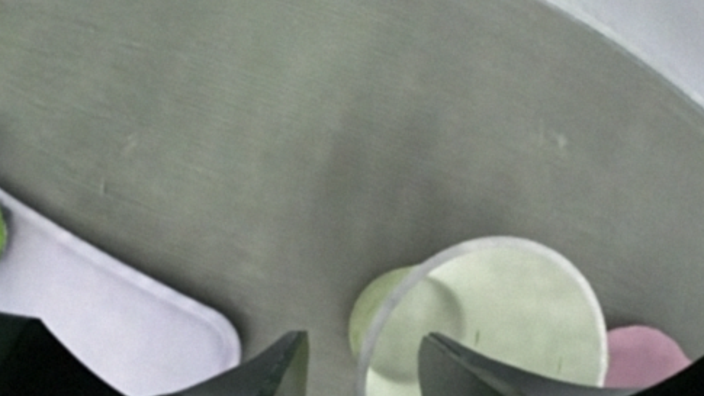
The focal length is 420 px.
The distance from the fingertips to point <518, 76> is 0.208 m.
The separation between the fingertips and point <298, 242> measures 0.109 m.
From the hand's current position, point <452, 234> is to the right.
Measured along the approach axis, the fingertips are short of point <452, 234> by 0.103 m.
